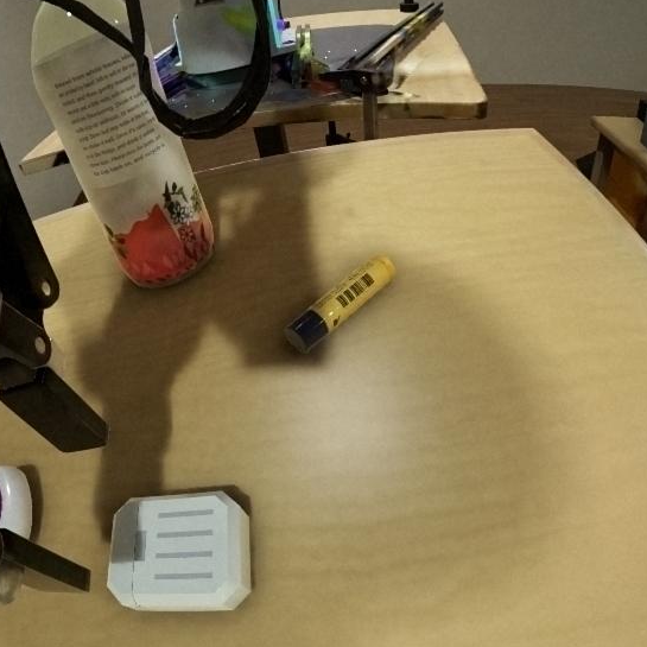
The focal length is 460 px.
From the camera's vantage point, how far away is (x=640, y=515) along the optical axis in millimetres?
145

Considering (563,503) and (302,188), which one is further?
(302,188)

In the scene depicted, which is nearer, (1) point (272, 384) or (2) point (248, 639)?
(2) point (248, 639)

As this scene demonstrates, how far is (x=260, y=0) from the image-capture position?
0.152 m

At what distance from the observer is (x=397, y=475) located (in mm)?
177

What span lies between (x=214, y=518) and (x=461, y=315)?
0.507 ft

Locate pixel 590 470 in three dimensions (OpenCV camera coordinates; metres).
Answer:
(0.112, 0.059, 0.163)

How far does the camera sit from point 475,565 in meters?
0.146

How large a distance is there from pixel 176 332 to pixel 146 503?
0.370 ft

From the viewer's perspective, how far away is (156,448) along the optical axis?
0.199 m

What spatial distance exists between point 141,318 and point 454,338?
0.584ft

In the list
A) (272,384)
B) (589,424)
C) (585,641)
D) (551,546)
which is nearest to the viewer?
(585,641)

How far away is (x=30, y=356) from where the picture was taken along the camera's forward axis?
0.349ft

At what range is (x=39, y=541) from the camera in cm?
16.9

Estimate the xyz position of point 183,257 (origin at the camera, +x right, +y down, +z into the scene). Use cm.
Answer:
(-8.4, -4.1, 26.8)

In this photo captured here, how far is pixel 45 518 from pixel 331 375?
6.14 inches

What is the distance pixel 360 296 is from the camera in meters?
0.233
